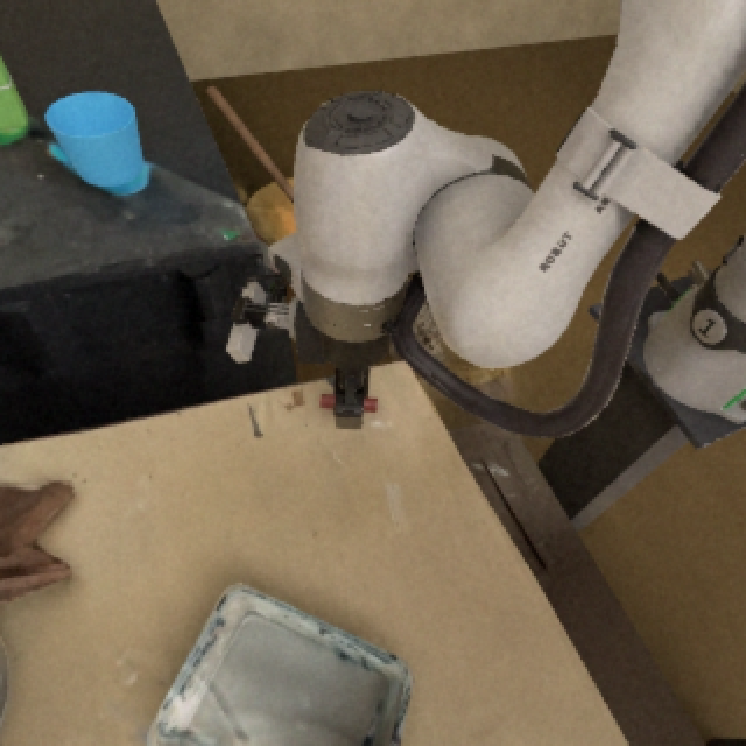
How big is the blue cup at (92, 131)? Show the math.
Real span ≈ 14.8 cm
Opposite edges: (86, 93), (102, 186)
Span in the image = √((102 − 86)² + (186 − 93)²) = 94 px
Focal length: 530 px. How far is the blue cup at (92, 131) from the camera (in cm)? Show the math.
Distance = focal length × real span / span in the image = 530 × 14.8 / 94 = 83.4 cm
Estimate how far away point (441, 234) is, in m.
0.348
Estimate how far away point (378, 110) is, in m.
0.329
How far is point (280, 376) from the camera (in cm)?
122.6
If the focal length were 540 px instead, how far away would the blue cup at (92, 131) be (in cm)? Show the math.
Distance = focal length × real span / span in the image = 540 × 14.8 / 94 = 85.0 cm
